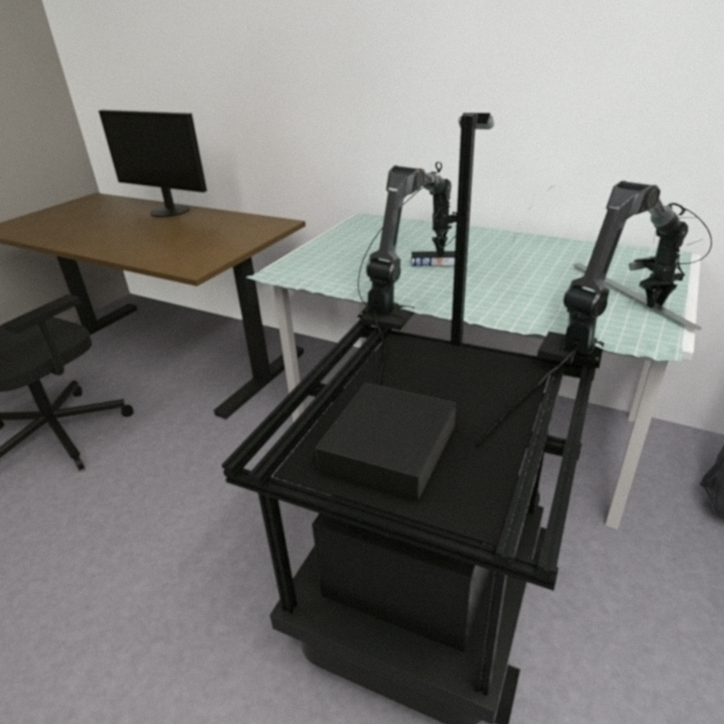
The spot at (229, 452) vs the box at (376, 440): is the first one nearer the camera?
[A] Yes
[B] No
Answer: B
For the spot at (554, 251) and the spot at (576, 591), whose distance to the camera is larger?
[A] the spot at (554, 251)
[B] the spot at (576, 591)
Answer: A
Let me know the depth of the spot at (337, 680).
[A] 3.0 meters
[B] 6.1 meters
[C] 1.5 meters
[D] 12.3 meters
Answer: C
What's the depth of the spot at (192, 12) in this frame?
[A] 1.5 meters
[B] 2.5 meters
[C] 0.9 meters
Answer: B
